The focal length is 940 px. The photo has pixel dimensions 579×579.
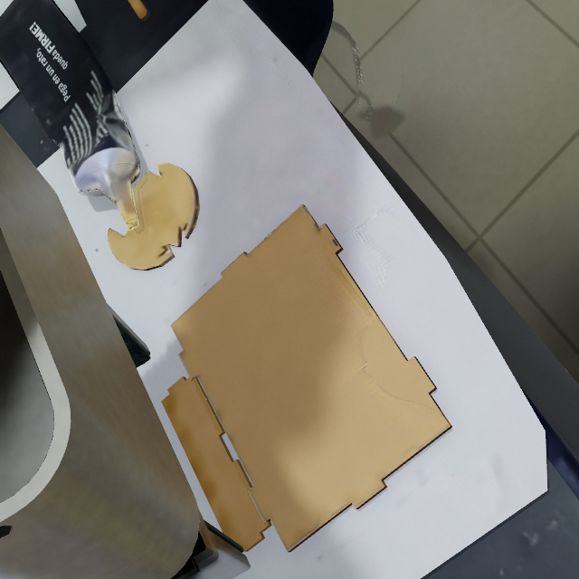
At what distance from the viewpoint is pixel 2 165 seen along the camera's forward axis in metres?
0.26

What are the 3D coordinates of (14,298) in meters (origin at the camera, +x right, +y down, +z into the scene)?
(-0.061, 0.002, 0.208)

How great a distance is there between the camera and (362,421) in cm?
36.8

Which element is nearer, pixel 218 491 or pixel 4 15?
pixel 218 491

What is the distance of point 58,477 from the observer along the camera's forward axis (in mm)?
188

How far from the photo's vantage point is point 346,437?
14.55 inches

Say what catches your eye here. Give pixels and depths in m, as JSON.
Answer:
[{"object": "round tan wooden disc", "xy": [141, 242], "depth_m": 0.454}, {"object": "black glue tube", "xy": [38, 62], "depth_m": 0.524}, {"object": "tan wooden panel", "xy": [319, 398], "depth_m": 0.380}, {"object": "tan wooden strip", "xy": [189, 413], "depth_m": 0.414}]

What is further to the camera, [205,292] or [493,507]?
[205,292]

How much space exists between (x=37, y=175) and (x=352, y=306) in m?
0.14

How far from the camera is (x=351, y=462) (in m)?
0.37

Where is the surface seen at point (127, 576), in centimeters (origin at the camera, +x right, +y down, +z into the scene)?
(-4.2, 7.4, 24.1)

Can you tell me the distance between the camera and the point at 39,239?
0.837 ft

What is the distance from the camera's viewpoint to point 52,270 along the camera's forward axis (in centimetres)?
24.9

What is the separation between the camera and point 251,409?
396 millimetres

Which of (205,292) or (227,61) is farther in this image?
(227,61)

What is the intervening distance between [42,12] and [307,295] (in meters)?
0.26

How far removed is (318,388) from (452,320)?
0.06 m
